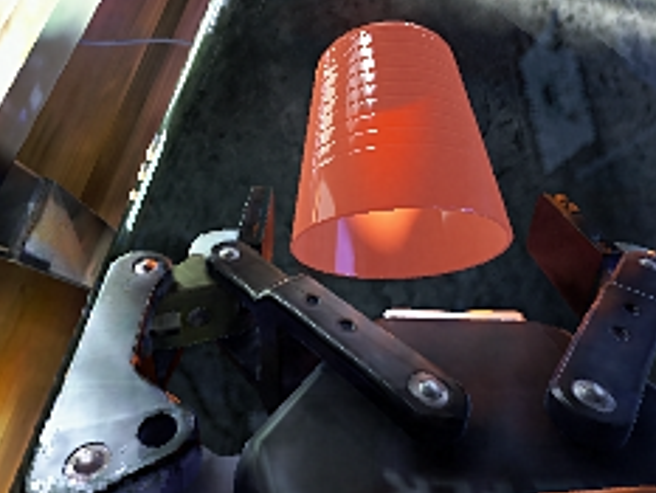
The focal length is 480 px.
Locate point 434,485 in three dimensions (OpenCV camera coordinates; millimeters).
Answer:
(14, 33, 71)

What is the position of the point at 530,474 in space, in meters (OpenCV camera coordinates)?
(0.029, 0.032, 0.074)

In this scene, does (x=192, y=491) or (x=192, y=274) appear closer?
(x=192, y=491)

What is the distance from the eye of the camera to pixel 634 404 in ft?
0.256

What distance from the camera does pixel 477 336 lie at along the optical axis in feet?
0.321

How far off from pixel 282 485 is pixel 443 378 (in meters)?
0.029

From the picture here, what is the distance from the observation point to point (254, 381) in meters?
0.111

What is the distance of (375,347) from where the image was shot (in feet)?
0.275

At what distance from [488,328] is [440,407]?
0.099ft

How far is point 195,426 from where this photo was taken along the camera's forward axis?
0.074m

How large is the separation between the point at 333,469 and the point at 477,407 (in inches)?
1.05

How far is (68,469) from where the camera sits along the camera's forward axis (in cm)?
6.7

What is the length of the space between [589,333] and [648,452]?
0.019 meters

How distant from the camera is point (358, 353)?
3.24 inches

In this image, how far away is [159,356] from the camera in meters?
0.115

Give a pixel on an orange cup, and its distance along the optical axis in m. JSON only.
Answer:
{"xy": [381, 153], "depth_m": 0.145}
